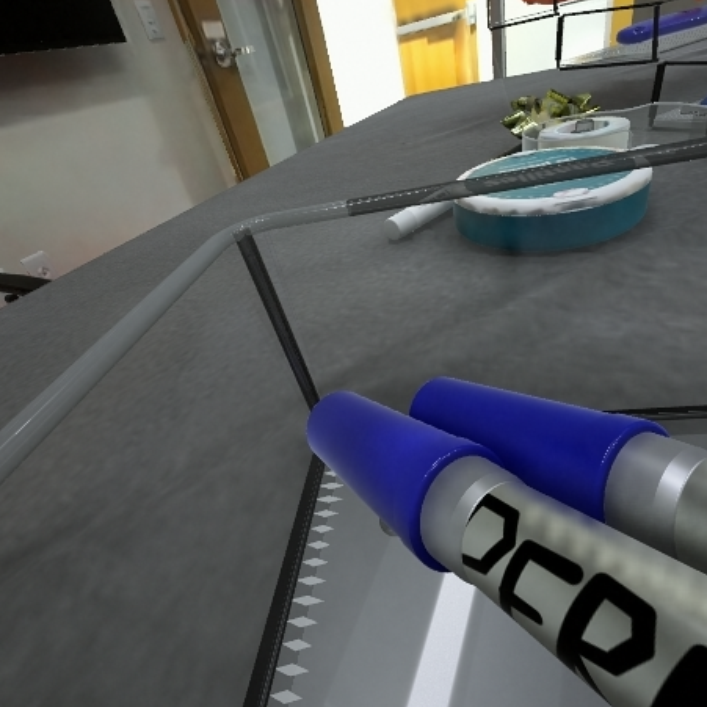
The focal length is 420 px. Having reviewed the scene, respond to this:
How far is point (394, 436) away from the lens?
2.56 inches

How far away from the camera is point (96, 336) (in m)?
0.188

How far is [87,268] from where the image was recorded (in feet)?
0.903

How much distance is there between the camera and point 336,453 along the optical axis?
76 mm

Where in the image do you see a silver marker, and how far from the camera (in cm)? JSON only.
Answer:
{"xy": [698, 671], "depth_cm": 2.8}

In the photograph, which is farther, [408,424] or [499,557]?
[408,424]

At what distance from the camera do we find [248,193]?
1.146ft

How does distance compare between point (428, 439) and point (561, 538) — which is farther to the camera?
point (428, 439)

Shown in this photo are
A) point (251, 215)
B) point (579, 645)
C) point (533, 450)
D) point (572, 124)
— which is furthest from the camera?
point (251, 215)

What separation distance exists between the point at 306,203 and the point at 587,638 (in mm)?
288

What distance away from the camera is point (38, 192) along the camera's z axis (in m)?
1.270

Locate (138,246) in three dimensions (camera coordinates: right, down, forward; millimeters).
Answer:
(-146, -75, 290)

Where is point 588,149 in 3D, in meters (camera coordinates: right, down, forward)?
(0.109, -0.094, 0.181)

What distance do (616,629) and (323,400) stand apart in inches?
2.53

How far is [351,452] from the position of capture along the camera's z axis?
7.1 cm

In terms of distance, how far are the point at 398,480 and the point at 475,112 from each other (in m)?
0.484

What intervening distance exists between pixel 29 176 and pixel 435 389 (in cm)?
160.6

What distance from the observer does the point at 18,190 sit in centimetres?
122.7
